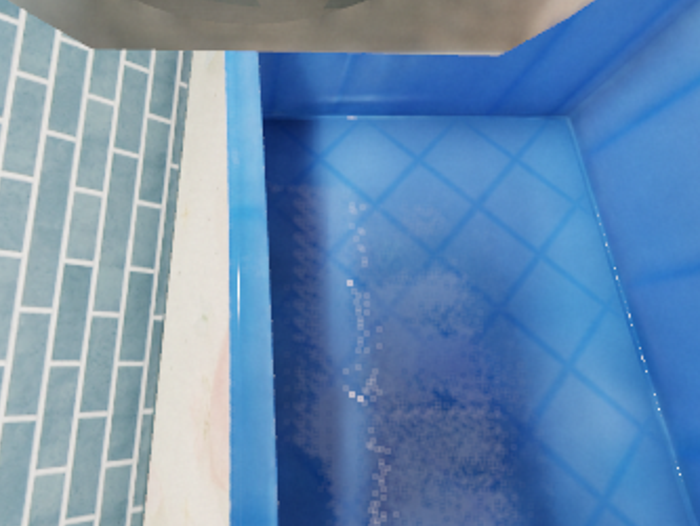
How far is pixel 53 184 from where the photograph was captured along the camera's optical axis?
17.06 inches

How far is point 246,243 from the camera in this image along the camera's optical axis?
6.9 centimetres

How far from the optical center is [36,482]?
1.354ft

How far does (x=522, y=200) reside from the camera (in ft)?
0.525

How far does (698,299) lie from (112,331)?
1.744 ft

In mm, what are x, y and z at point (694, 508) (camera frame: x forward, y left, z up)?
(140, -84, -65)

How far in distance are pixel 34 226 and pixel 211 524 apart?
1.234 ft

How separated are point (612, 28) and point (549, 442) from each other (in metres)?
0.116

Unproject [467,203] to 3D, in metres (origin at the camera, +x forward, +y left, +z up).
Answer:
(0.154, -0.033, 0.020)

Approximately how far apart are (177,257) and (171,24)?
52.5 cm

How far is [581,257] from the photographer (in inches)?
6.25

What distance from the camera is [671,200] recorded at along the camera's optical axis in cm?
14.5

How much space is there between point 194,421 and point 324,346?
0.351 m

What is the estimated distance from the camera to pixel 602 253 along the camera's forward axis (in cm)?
16.1

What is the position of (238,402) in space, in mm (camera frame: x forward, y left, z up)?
(61, 18, -21)

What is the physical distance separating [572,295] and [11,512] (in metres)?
0.576

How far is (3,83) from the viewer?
39.7cm

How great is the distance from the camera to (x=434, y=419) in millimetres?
128
